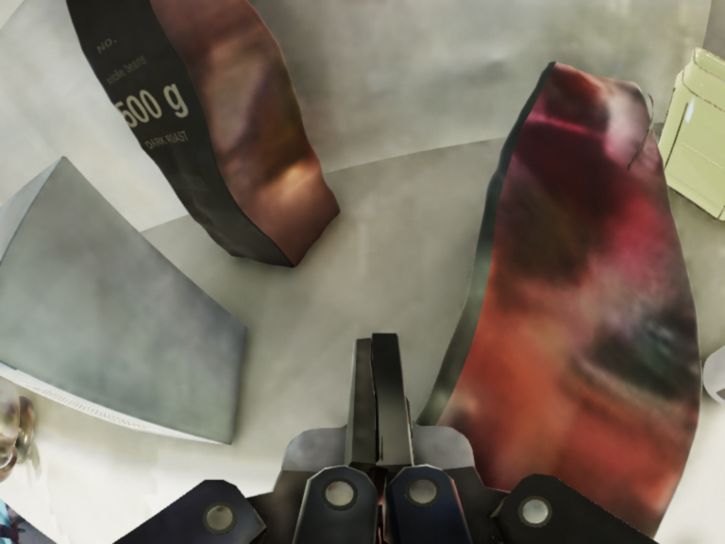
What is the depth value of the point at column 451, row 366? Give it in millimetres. 90 mm.
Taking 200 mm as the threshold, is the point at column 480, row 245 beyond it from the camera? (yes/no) No.
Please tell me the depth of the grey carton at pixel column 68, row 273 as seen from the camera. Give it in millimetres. 82 mm.
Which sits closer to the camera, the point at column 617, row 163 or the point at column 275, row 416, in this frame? The point at column 617, row 163.
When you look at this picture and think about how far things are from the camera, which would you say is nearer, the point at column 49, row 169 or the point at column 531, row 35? The point at column 49, row 169.
